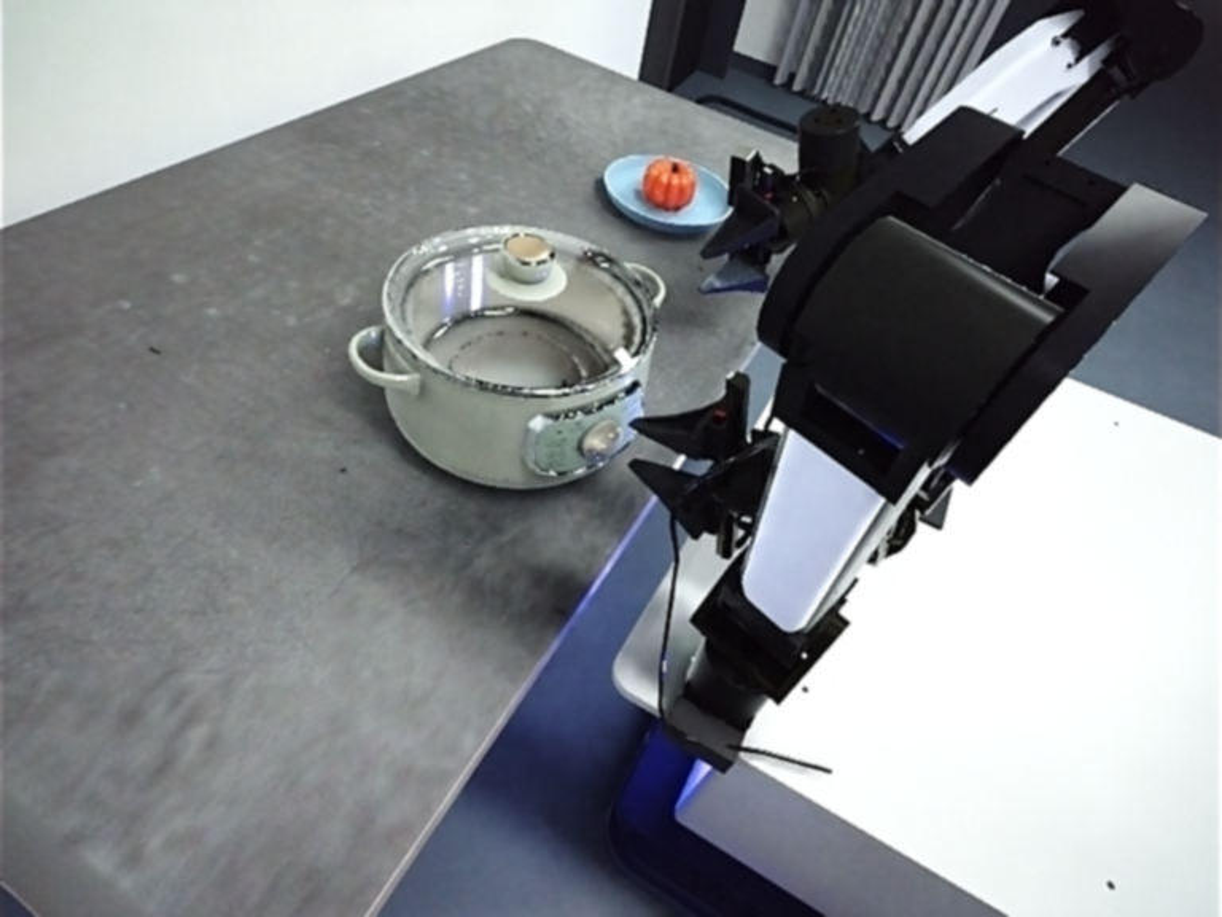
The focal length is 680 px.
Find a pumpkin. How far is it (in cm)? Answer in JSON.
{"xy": [675, 193], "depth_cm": 97.3}
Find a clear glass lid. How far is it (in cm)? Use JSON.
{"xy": [473, 293], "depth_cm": 55.6}
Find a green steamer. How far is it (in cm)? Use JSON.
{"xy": [564, 437], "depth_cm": 55.4}
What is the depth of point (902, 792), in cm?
50.0
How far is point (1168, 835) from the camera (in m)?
0.506
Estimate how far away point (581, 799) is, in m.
1.170
